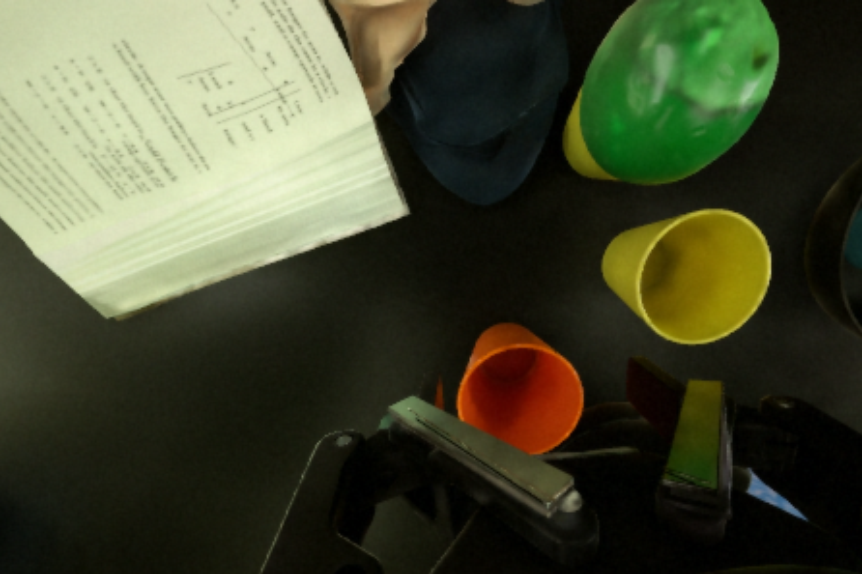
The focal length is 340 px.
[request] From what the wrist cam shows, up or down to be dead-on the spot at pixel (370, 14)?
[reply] Up.
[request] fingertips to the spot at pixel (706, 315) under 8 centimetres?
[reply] No.
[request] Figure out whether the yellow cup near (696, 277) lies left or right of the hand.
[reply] Right.
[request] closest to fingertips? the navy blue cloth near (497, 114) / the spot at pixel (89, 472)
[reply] The navy blue cloth near (497, 114).
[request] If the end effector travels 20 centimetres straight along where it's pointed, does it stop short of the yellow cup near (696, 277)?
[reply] No.
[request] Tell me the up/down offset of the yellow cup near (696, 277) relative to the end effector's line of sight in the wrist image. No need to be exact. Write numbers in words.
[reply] Up by three centimetres.
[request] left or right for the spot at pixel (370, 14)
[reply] Left.
